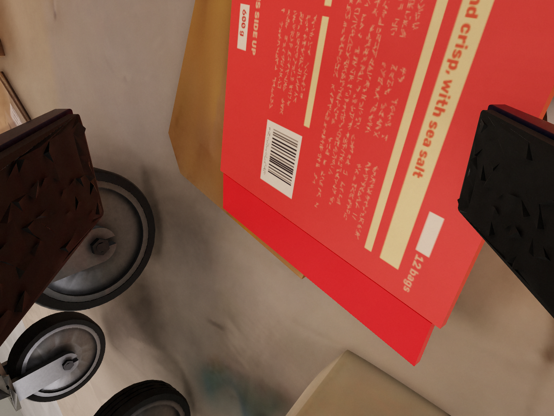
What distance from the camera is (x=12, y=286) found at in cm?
6.2

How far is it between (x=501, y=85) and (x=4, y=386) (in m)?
0.903

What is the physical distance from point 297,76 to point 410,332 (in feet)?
0.576

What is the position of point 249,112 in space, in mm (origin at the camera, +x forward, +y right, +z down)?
(303, -22, -75)

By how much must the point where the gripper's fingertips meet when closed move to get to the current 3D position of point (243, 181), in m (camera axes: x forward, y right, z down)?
(0.239, -0.030, -0.012)

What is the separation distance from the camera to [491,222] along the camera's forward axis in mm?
81

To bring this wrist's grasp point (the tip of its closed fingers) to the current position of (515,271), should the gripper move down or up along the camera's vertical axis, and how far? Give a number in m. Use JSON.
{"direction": "down", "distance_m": 0.022}

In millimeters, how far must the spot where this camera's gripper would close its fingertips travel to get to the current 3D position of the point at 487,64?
127

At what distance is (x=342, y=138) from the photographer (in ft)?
0.776

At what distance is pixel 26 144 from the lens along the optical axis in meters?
0.067

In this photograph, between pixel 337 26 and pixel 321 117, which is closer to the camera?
pixel 337 26

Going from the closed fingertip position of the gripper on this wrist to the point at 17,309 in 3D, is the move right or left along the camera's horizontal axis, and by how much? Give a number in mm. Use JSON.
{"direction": "left", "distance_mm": 43}

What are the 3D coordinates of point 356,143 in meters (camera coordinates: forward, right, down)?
(0.229, 0.047, -0.038)

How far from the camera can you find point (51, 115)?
3.14 inches

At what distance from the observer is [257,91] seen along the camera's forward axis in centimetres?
28.9

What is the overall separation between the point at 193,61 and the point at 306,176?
0.605 ft

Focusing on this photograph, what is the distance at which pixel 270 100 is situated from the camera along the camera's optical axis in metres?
0.281

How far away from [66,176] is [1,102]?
3.209 ft

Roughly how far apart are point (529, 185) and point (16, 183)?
88 mm

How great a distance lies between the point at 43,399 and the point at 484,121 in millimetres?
948

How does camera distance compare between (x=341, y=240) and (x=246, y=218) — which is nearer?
(x=341, y=240)

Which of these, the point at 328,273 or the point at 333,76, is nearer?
the point at 333,76

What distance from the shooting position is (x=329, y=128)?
24.3 centimetres

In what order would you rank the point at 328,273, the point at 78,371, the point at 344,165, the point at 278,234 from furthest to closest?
the point at 78,371, the point at 278,234, the point at 328,273, the point at 344,165

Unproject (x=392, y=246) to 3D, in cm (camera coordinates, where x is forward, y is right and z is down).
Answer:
(22.6, 6.7, 2.3)

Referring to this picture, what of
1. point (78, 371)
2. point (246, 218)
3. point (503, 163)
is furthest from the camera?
point (78, 371)

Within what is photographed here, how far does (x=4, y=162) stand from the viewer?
61 millimetres
